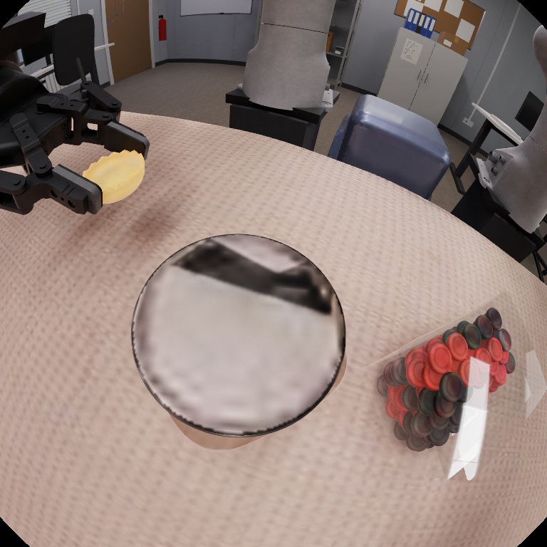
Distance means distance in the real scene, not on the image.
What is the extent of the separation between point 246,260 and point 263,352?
0.103 feet

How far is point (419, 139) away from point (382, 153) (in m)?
0.076

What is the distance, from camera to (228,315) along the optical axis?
0.073 meters

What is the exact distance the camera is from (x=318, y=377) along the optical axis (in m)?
0.066

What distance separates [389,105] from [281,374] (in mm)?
585

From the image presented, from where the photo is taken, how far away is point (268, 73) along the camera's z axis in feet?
1.006

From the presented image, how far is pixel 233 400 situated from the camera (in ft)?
0.197

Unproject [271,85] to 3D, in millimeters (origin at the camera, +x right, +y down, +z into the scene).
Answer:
(-3, -295, 321)

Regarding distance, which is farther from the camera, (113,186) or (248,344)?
(113,186)

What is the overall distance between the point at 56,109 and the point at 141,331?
0.592 ft

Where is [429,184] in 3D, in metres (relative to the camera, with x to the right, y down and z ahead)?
(0.292, -0.168, 0.391)

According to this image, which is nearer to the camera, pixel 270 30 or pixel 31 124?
pixel 31 124

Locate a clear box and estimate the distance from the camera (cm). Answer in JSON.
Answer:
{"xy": [391, 380], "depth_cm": 12.2}

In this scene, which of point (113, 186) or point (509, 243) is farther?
point (509, 243)

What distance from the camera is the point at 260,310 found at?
75 mm

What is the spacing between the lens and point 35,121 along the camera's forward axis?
9.6 centimetres

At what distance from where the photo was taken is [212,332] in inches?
2.73

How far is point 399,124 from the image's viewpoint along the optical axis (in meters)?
0.351
